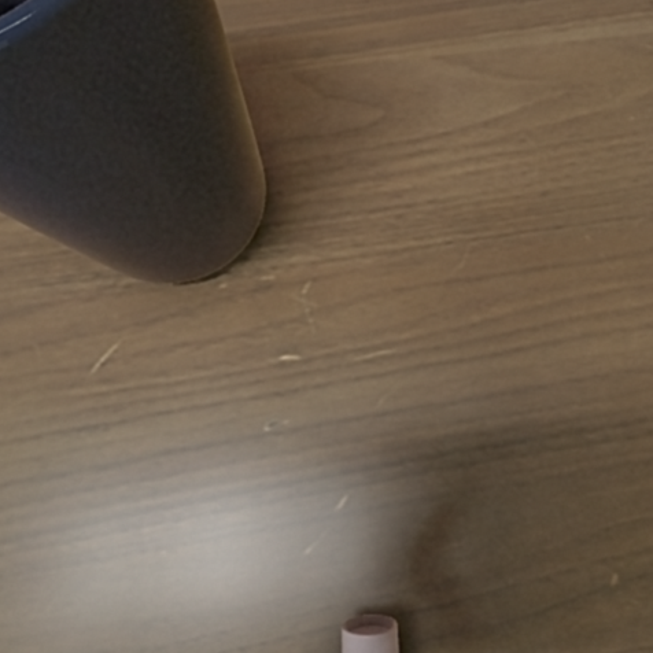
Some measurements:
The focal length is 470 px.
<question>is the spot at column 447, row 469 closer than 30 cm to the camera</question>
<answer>Yes</answer>
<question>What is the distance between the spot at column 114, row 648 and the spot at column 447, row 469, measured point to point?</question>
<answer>12.2 cm</answer>
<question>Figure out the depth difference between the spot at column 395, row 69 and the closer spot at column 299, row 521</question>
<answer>4.0 cm</answer>
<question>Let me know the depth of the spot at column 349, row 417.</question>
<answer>15.9 cm</answer>
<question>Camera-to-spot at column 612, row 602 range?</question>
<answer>13.2 cm</answer>
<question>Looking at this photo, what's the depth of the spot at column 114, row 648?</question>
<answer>14.9 cm</answer>
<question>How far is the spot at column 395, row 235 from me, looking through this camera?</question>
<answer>17.4 cm</answer>
